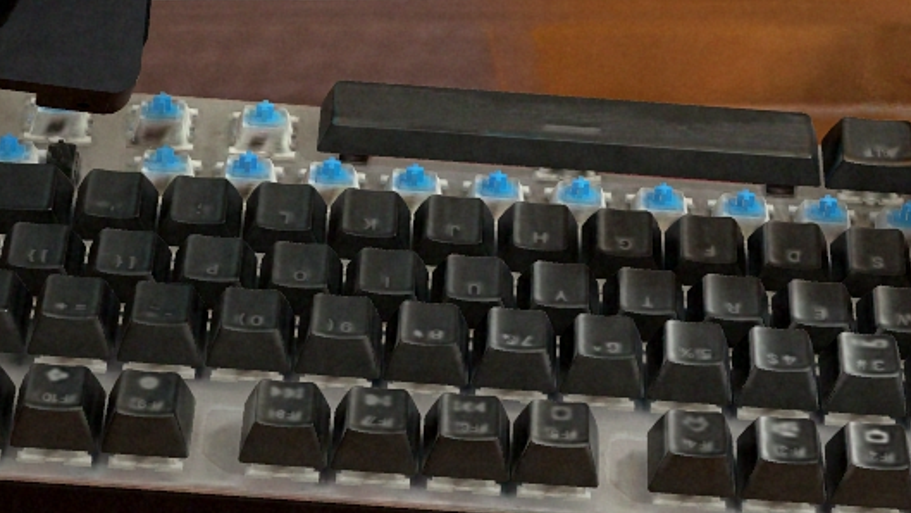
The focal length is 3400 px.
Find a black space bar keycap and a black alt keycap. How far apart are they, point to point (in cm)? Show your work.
Black space bar keycap: pixel (643, 135), depth ≈ 80.0 cm
Black alt keycap: pixel (889, 148), depth ≈ 80.3 cm
Offset across the image ≈ 5.8 cm
Depth offset = 80.3 − 80.0 = 0.3 cm
Total distance = √(offset across the image² + depth offset²) = √(5.8² + 0.3²) = 5.8 cm
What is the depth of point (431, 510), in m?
0.721
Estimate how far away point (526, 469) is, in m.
0.718
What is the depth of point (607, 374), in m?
0.740
